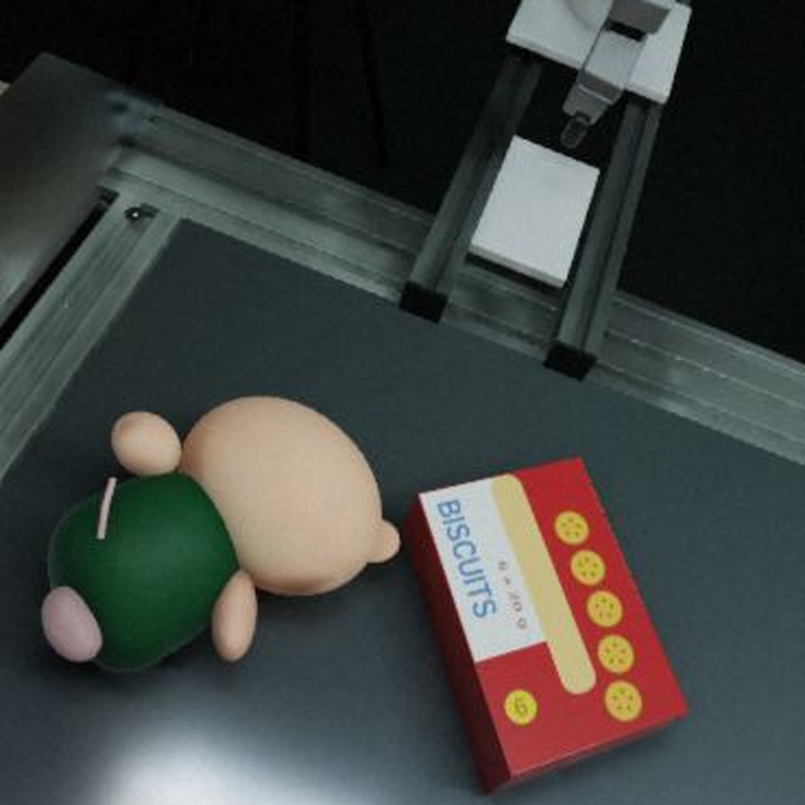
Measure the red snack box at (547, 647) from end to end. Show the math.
Real span ≈ 15.3 cm
Opposite edges: (485, 477), (588, 758)
Apparent span = √((588 − 485)² + (758 − 477)²) = 299 px
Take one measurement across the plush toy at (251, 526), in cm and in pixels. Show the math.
Real span ≈ 15.7 cm
Opposite edges: (48, 555), (381, 509)
Apparent span = √((381 − 48)² + (555 − 509)²) = 336 px
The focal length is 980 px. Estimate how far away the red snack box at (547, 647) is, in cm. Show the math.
Distance = focal length × real span ÷ apparent span = 980 × 15.3 ÷ 299 = 50.1 cm
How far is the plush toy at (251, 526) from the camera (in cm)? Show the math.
Distance = focal length × real span ÷ apparent span = 980 × 15.7 ÷ 336 = 45.8 cm
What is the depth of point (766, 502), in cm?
65.5
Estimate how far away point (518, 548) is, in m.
0.534
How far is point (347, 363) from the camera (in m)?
0.632
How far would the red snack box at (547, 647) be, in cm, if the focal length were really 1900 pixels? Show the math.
Distance = focal length × real span ÷ apparent span = 1900 × 15.3 ÷ 299 = 97.2 cm
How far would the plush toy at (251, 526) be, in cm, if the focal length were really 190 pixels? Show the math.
Distance = focal length × real span ÷ apparent span = 190 × 15.7 ÷ 336 = 8.9 cm
